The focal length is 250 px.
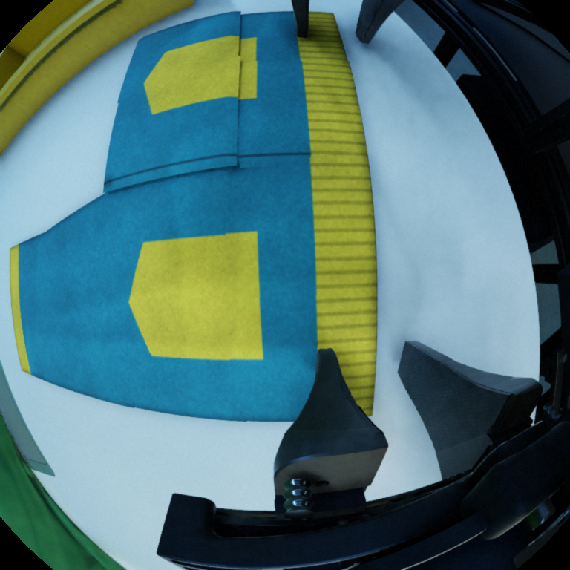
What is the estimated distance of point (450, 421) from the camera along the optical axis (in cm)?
7.4

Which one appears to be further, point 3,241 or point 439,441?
point 3,241

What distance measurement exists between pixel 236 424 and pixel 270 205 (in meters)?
0.128

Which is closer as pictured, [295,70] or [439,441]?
[439,441]

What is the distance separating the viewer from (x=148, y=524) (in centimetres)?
15.1

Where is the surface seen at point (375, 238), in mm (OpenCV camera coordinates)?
(48, -24, 126)

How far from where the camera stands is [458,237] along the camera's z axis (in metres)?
0.123

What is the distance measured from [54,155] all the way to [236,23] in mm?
187

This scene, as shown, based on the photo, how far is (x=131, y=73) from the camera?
0.377 ft

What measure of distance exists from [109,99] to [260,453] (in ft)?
0.949

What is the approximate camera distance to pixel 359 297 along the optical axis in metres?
0.123

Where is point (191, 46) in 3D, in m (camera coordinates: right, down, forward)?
(-0.066, -0.168, 0.112)

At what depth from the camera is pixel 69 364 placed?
138 millimetres

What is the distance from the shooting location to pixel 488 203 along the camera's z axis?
120mm

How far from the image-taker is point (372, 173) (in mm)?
124

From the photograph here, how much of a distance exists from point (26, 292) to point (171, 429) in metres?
0.176

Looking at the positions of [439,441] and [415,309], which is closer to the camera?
[439,441]
